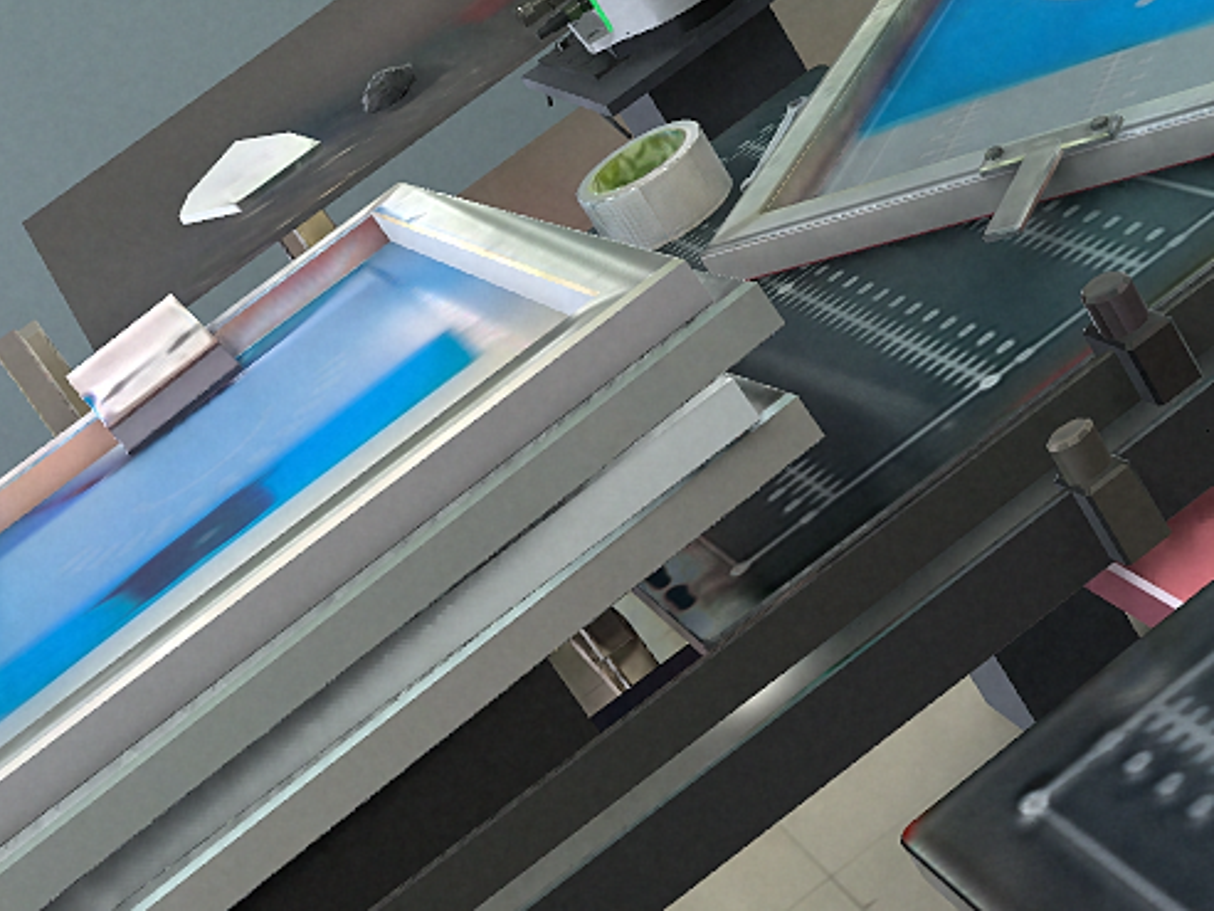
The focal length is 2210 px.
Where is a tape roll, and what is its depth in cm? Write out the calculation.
Location: (682, 159)
Endpoints: (594, 227), (715, 150)
Size in the image = √((715 - 594)² + (227 - 150)²) = 143 px
True size ≈ 10.0 cm
Depth = focal length × true size / size in the image = 2210 × 10.0 / 143 = 154.5 cm
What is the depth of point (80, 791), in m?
0.956
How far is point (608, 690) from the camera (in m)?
2.754
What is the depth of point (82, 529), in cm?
140.1
